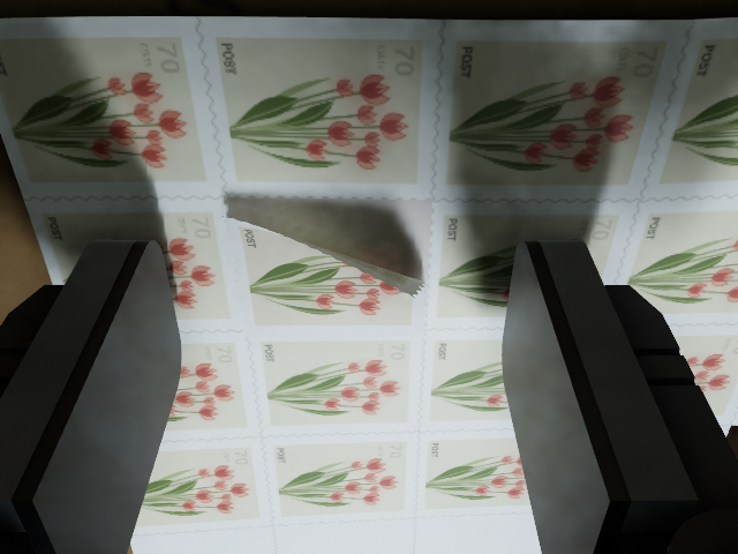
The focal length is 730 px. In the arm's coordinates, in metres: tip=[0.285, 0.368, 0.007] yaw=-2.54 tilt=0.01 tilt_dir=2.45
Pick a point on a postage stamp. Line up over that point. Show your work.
Postage stamp: at (281, 277)
Going straight down, the gripper lands at: (340, 275)
Error right in the image ≈ -0.007 m
Error up in the image ≈ -0.001 m
Image right, in the arm's axes = (cos(yaw), sin(yaw)) = (cos(-2.54), sin(-2.54)) = (-0.824, -0.566)
Image up, in the arm's axes = (-sin(yaw), cos(yaw)) = (0.566, -0.824)
Move = error right × image right + error up × image up = -0.007 × (-0.824, -0.566) + (-0.001) × (0.566, -0.824) = (0.005, 0.005) m
Goal = tip + move = (0.285, 0.368) + (0.005, 0.005) = (0.290, 0.373) m
Length of the move = √(0.005² + 0.005²) = 0.007 m
Lined up to begin with (within 0.02 m)? 0.007 < 0.02, so yes
